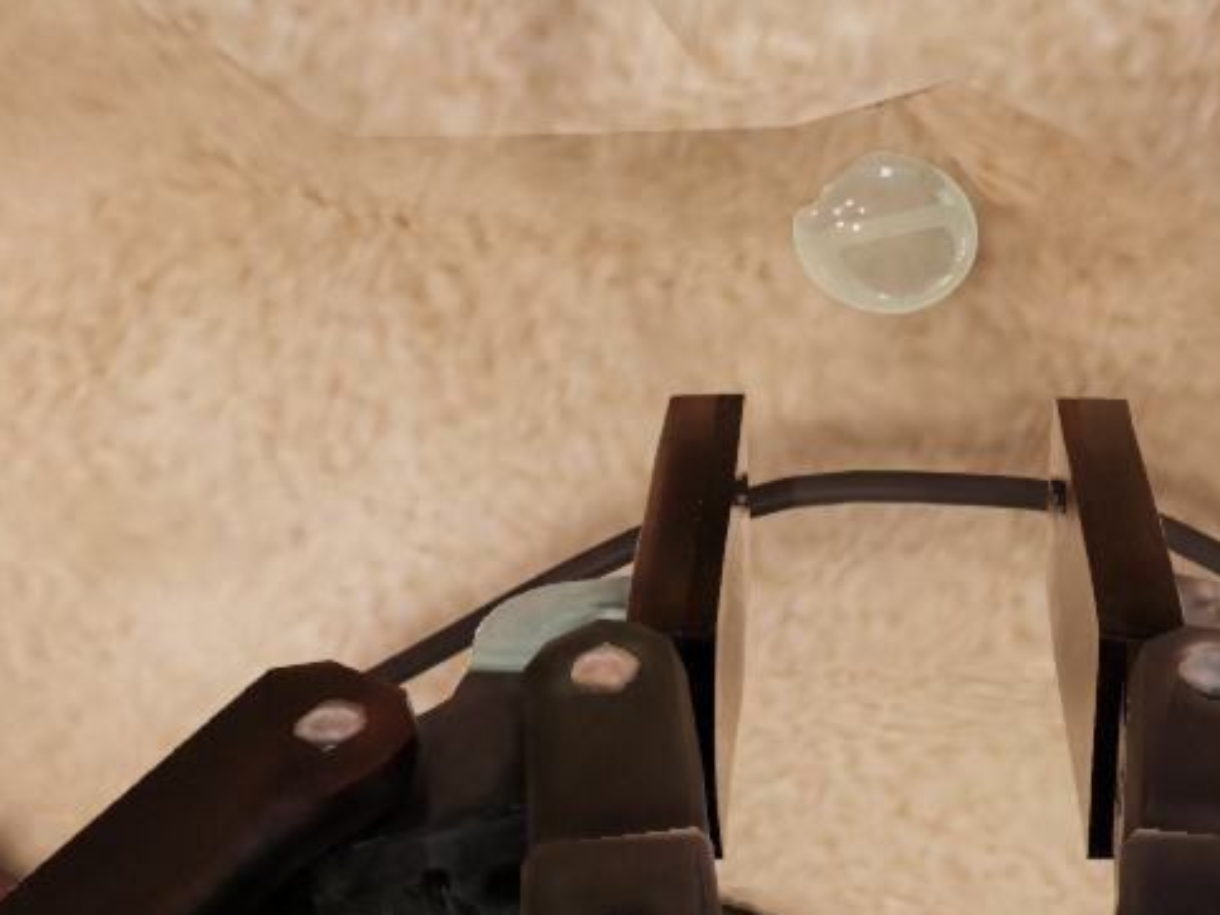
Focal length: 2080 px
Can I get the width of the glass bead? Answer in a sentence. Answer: I'd say 1.8 centimetres.
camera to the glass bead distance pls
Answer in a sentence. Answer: It's roughly 22.2 centimetres from the lens.
